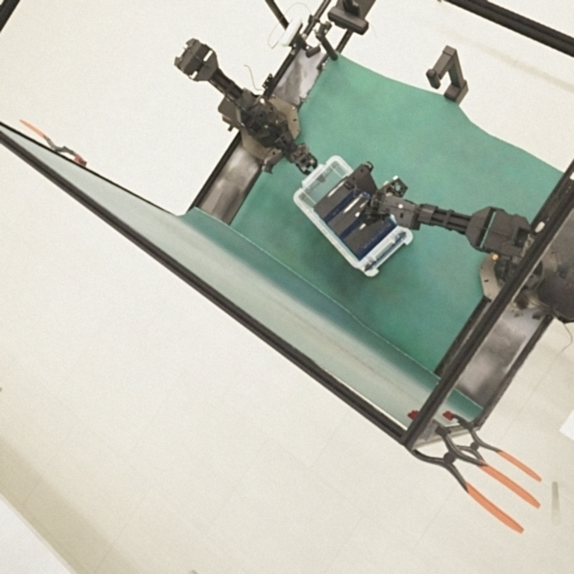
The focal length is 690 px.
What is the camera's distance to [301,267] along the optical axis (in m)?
2.190

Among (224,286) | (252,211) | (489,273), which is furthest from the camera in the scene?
(252,211)

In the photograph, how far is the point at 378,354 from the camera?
195.4cm

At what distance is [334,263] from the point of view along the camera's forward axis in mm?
2153

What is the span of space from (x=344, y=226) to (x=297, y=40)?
2.207 ft

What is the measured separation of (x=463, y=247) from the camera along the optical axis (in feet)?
6.638

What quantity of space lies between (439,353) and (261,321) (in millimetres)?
989

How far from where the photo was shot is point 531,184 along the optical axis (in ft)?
6.515

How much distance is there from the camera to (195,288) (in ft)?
3.762

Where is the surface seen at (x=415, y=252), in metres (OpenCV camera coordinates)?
(0.387, -0.104, 2.069)

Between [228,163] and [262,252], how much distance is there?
354 millimetres

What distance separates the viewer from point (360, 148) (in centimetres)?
218.8

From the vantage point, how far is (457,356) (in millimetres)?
981

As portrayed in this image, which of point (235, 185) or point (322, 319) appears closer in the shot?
point (322, 319)

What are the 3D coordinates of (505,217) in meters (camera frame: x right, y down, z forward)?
(0.486, -0.154, 1.533)

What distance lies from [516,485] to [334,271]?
123.7cm

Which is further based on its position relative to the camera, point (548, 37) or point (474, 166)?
point (474, 166)

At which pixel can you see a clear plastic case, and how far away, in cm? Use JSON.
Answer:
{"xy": [326, 179], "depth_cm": 209.2}
